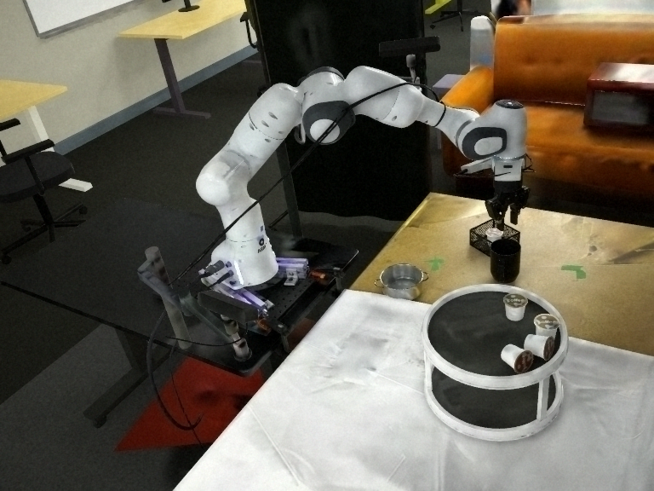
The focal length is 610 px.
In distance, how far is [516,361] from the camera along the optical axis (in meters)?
1.181

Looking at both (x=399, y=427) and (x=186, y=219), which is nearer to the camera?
(x=399, y=427)

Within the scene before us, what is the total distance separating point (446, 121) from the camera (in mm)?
1574

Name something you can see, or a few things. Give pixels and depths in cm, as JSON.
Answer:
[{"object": "black cup", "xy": [501, 267], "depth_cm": 164.0}, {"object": "small white cup", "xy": [517, 304], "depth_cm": 130.2}, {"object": "silver bowl", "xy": [400, 280], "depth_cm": 178.5}, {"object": "black mesh box", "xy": [473, 241], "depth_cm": 188.6}]

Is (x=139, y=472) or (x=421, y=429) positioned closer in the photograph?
(x=421, y=429)

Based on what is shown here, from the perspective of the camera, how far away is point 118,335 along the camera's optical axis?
246.4cm

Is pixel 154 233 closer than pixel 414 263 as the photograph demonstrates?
No

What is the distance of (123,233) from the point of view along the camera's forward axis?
224.2 cm

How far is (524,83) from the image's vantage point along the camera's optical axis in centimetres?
335.7

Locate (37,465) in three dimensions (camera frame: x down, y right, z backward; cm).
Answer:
(84.1, -110.9, -232.7)

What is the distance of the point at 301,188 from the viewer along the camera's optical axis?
3.448m

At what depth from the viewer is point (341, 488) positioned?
1241 mm

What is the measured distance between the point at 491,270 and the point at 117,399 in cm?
160.5

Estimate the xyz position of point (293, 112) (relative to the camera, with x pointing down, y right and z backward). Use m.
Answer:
(-0.310, -0.079, -1.421)

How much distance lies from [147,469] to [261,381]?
0.547m

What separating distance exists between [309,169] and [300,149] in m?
0.126

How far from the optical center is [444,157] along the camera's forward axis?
11.004ft

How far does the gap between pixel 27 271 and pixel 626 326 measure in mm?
1889
